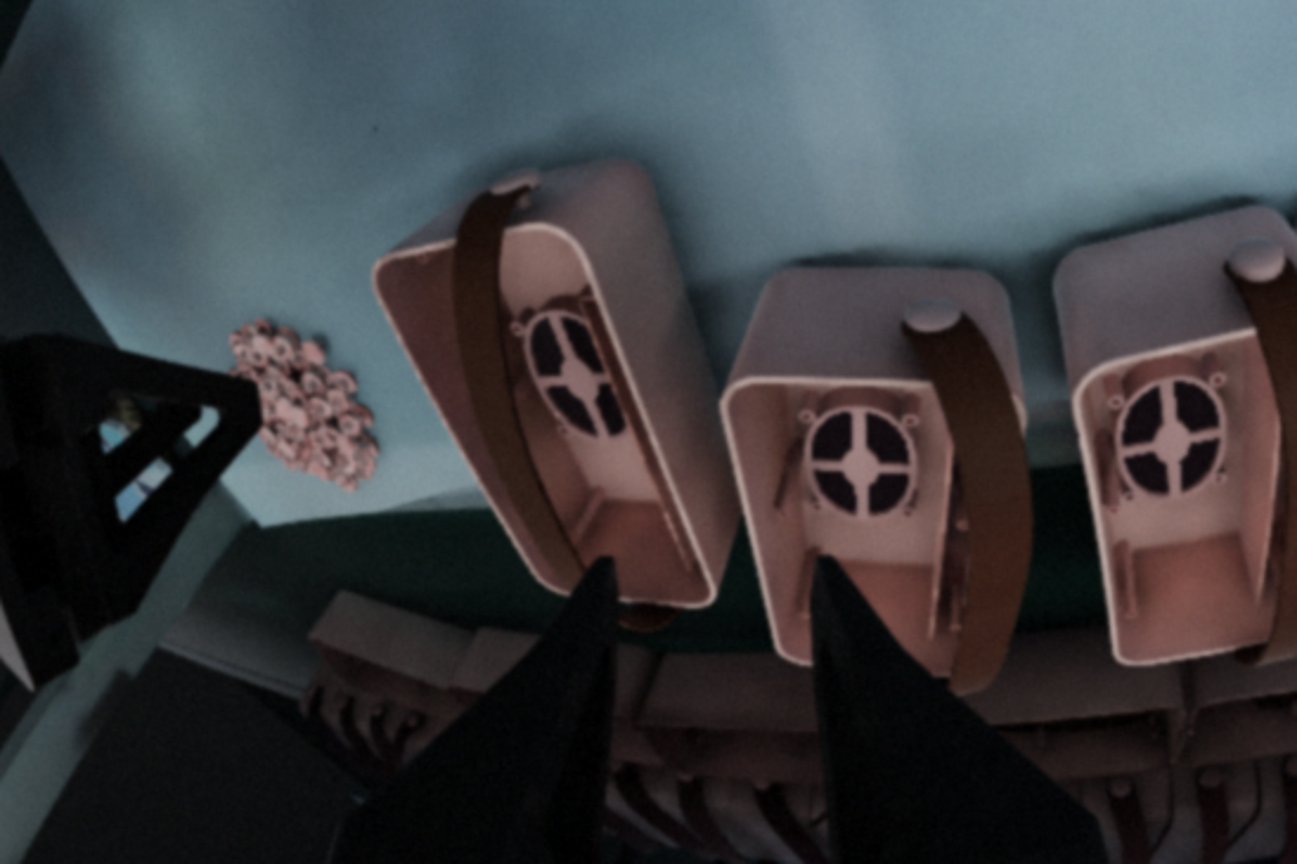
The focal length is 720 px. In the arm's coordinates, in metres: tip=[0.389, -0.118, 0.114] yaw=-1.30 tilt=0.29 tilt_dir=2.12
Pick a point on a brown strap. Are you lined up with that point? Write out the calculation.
Brown strap: pixel (517, 460)
Going straight down, the gripper lands at: (827, 245)
Offset right in the picture: about -0.075 m
Offset up in the picture: about -0.036 m
Picture right, in the arm's axes = (cos(yaw), sin(yaw)) = (cos(-1.30), sin(-1.30)) = (0.267, -0.964)
Picture up, in the arm's axes = (-sin(yaw), cos(yaw)) = (0.964, 0.267)
Move = offset right * picture right + offset up * picture up = -0.075 * (0.267, -0.964) + (-0.036) * (0.964, 0.267) = (-0.055, 0.063) m
Target = tip + move = (0.389, -0.118) + (-0.055, 0.063) = (0.334, -0.055) m
Length of the move = sqrt((-0.055)^2 + 0.063^2) = 0.084 m
Lined up (within 0.02 m)? 0.084 >= 0.02, so no
